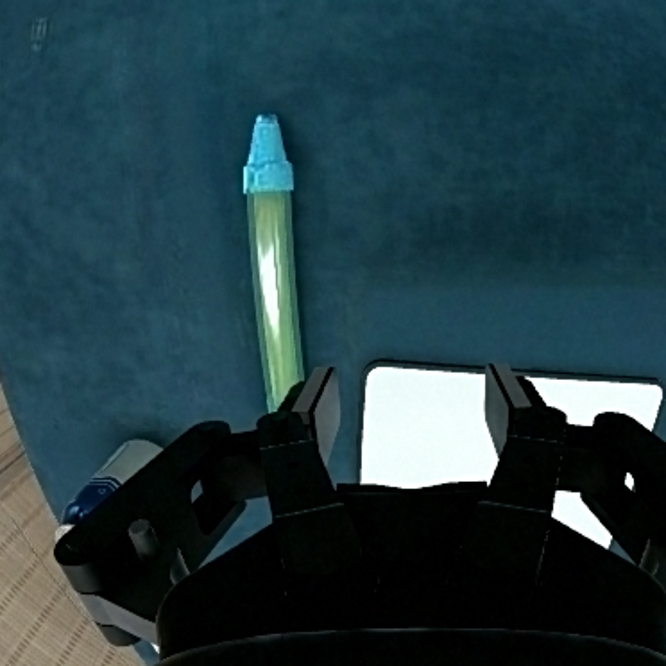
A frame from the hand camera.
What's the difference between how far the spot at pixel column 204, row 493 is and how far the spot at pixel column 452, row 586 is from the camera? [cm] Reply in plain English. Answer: About 5.7 cm further away.
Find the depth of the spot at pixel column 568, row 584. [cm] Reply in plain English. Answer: That's 5.5 cm.
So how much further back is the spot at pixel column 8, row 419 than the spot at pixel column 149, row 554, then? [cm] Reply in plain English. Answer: The spot at pixel column 8, row 419 is 60.1 cm farther back.
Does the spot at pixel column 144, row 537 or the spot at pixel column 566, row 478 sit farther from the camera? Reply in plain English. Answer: I think the spot at pixel column 566, row 478.
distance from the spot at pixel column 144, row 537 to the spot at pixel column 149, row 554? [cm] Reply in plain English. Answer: Best guess: 0.4 cm.
